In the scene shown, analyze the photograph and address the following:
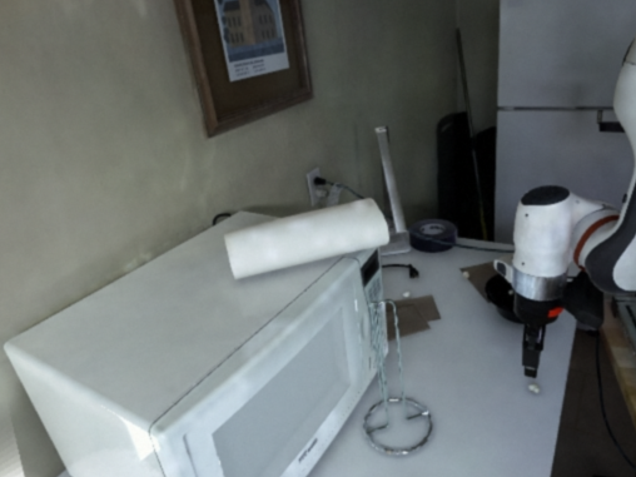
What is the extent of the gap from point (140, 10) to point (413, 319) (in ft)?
2.97

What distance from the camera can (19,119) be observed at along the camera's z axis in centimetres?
78.2

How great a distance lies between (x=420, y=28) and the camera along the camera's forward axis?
2094 millimetres

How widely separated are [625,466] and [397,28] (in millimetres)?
1815

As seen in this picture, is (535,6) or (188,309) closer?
(188,309)

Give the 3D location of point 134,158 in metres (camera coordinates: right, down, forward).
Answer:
(-0.363, -0.163, 0.964)

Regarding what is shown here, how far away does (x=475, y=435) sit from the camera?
84.8cm

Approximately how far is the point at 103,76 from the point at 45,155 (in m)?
0.18

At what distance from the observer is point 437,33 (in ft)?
7.51

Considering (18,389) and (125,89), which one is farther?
(125,89)

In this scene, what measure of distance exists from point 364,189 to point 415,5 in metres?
0.90

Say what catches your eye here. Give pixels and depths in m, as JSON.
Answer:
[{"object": "white microwave", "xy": [179, 354], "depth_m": 0.680}, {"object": "white desk lamp", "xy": [400, 243], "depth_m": 1.507}, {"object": "white tissue roll", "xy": [339, 222], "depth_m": 0.833}]

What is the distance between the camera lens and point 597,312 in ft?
2.33

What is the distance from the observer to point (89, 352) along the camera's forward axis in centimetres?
71.5

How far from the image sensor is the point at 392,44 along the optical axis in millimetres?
1875

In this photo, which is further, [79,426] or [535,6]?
[535,6]

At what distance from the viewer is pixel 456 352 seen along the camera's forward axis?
1042 millimetres

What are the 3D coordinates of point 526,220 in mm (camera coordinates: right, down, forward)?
(328, -28, 708)
